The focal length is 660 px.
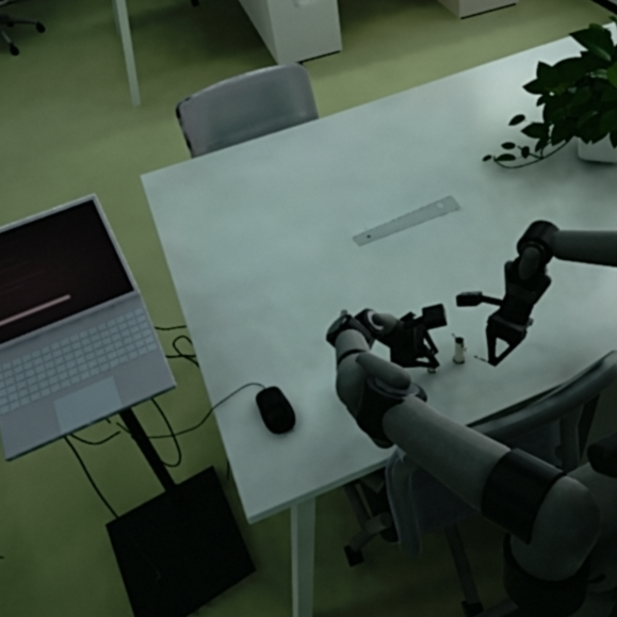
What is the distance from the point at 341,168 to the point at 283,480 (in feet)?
3.17

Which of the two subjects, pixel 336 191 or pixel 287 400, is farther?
pixel 336 191

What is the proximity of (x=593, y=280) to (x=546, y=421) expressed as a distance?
50.6 cm

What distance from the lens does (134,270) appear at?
111.22 inches

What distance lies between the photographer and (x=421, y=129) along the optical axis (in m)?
1.95

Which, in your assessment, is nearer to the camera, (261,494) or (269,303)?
(261,494)

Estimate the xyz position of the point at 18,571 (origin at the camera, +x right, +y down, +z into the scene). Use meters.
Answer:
(-0.846, 0.766, 1.986)

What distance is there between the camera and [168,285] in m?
2.73

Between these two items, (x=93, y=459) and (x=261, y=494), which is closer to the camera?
(x=261, y=494)

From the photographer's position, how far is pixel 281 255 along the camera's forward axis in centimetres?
165.4

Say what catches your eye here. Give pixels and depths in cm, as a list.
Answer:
- table cable cover lid (425,212): 168.4 cm
- green plant (601,91): 152.4 cm
- black computer mouse (272,401): 131.4 cm
- laptop (76,290): 128.1 cm

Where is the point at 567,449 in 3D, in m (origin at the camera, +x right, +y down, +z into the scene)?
(0.557, 0.301, 1.416)

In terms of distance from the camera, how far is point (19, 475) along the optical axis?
87.00 inches

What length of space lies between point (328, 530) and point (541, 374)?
89.9 cm

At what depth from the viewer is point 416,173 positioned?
1805 mm

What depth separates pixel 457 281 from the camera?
1.51 meters

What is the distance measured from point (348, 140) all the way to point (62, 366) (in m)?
1.11

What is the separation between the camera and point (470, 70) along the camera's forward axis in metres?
2.14
